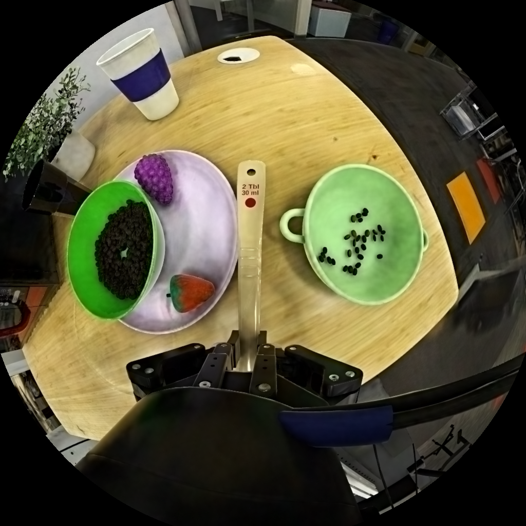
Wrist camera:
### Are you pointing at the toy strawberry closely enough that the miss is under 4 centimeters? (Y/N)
N

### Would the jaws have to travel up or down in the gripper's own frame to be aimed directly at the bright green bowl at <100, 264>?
up

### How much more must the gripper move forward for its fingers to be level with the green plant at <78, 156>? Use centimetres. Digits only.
1.3

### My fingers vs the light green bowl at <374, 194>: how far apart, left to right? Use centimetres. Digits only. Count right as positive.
15.9

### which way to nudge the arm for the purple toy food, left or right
left

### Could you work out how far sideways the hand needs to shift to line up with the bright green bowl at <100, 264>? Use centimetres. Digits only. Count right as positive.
-21.5

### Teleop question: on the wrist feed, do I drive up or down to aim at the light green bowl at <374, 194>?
up

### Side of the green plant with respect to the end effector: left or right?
left

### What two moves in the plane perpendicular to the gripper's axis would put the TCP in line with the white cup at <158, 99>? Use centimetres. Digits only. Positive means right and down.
(-15.1, -33.0)

